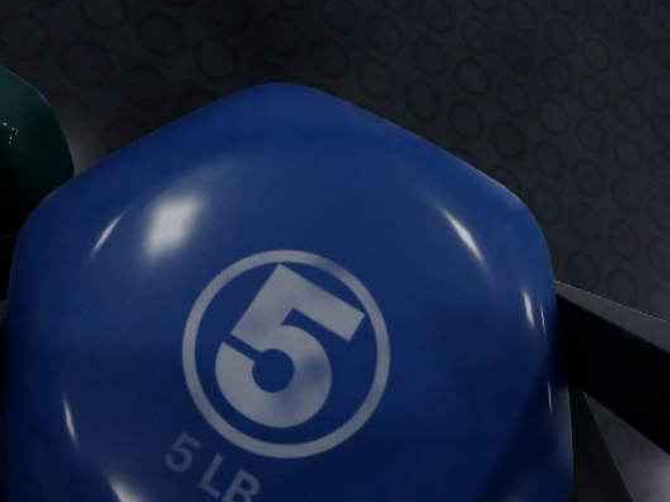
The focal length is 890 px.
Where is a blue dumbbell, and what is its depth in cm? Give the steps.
Location: (165, 308)
Edges: (2, 339), (561, 343)
Size in pixels = sqrt((561 - 2)**2 + (343 - 339)**2) = 559 px
True size ~ 6.6 cm
Depth = focal length * true size / size in pixels = 890 * 6.6 / 559 = 10.5 cm
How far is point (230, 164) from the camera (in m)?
0.11
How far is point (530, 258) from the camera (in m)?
0.11
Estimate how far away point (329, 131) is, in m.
0.11
